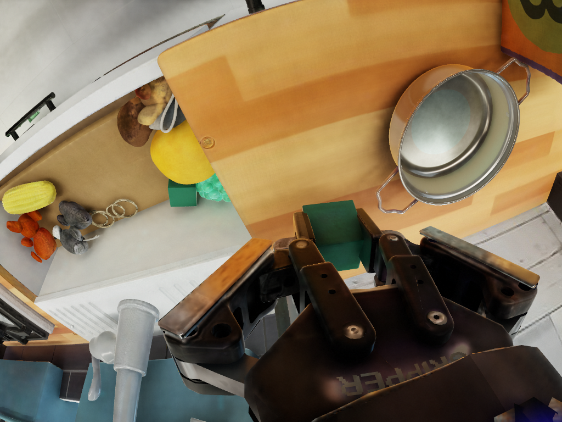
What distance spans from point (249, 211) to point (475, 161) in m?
0.178

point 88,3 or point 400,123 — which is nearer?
point 400,123

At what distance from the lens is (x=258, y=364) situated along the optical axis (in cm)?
7.0

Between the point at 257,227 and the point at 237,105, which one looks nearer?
the point at 237,105

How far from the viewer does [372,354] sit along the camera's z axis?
0.226 feet

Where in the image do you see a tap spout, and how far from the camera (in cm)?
(124, 388), 21.3 cm

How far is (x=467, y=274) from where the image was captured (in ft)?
0.329

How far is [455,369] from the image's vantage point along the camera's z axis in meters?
0.035

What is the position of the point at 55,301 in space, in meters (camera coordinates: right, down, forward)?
(-0.280, 0.112, 0.274)

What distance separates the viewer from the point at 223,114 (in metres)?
0.160

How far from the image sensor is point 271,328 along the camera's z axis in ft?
0.992

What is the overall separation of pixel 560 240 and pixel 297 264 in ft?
1.060

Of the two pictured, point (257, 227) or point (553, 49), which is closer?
point (553, 49)

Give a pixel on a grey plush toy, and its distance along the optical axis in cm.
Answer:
(67, 239), 28.8 cm

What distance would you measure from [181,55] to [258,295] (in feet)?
0.413

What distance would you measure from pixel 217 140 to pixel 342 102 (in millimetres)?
78

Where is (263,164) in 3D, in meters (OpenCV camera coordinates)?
(-0.011, -0.030, 0.186)

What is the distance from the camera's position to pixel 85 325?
0.315 m

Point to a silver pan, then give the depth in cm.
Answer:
(453, 160), 19.7 cm

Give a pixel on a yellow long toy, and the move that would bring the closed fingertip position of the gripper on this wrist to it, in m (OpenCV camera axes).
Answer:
(35, 194), offset (-0.299, -0.025, 0.071)

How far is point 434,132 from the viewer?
18.0 cm

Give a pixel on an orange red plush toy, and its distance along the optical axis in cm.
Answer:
(31, 227), 26.9 cm

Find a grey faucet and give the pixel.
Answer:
(138, 314)
